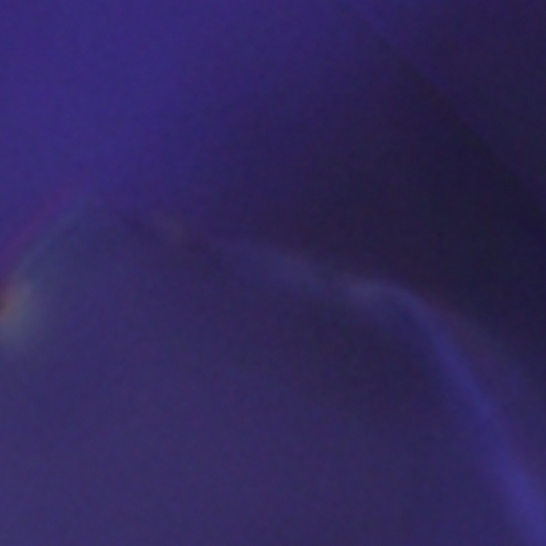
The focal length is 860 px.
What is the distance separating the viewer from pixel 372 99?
0.678 ft

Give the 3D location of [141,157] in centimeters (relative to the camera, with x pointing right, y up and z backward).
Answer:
(-3.0, 2.6, -19.4)

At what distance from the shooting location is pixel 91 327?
7.15 inches

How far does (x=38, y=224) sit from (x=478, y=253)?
9.9cm

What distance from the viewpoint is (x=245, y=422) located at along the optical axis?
0.591ft

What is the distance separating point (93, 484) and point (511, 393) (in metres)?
0.093

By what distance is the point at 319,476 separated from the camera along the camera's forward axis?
17.9 centimetres

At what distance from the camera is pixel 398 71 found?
0.210 metres

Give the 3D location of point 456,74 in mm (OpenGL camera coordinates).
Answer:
(44, 48, -212)

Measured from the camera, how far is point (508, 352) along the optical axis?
0.193m

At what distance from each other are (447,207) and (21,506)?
0.376ft

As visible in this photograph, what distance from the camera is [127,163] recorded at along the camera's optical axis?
19.3cm

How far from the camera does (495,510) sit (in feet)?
0.597

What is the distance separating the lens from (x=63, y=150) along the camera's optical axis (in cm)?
19.2

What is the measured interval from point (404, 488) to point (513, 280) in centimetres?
5.5

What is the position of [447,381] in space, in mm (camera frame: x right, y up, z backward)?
(39, -24, -189)
